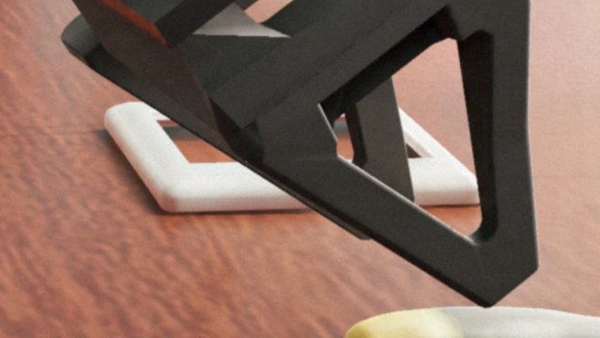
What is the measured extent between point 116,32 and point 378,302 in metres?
0.135

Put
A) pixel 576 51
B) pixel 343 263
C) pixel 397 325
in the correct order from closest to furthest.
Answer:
pixel 397 325 → pixel 343 263 → pixel 576 51

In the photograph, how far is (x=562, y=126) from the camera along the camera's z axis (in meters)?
0.799

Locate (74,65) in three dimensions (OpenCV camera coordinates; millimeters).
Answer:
(-70, -32, 843)

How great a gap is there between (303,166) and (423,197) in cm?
22.0

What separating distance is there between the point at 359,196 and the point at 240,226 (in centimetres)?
18.4

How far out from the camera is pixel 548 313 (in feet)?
1.874

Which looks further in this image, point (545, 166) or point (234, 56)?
point (545, 166)

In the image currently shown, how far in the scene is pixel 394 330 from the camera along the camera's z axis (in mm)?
555

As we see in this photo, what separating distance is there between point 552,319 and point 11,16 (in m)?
0.377

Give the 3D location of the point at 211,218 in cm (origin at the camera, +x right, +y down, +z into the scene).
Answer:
(-2.3, 1.3, 69.3)

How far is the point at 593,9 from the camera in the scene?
3.145ft

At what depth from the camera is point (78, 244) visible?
0.666 m

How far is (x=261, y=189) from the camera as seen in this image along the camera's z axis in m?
0.699

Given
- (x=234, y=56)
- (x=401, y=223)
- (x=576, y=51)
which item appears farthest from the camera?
(x=576, y=51)

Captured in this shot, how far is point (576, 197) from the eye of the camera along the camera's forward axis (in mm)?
727

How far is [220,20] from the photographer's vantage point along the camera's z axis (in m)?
0.500

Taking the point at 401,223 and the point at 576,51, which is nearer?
the point at 401,223

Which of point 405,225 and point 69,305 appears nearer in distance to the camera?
point 405,225

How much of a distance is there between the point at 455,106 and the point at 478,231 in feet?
0.934

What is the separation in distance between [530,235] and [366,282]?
0.391ft

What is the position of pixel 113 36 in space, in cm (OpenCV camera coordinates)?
(-3.6, -2.6, 52.7)

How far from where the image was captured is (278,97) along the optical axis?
483 mm
